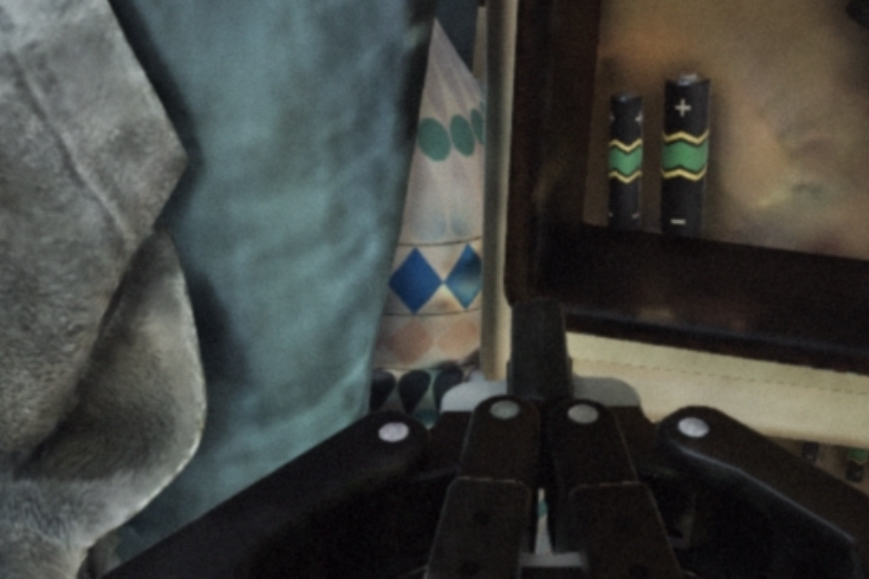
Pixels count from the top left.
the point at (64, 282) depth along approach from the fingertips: 4 centimetres
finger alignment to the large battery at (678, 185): right 4 centimetres / up 1 centimetre
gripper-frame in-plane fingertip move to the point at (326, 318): left 7 centimetres / down 5 centimetres
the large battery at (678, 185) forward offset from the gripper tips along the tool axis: 7 centimetres
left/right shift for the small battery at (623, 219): right 3 centimetres
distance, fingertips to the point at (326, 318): 12 centimetres
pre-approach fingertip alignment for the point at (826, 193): right 9 centimetres / up 0 centimetres
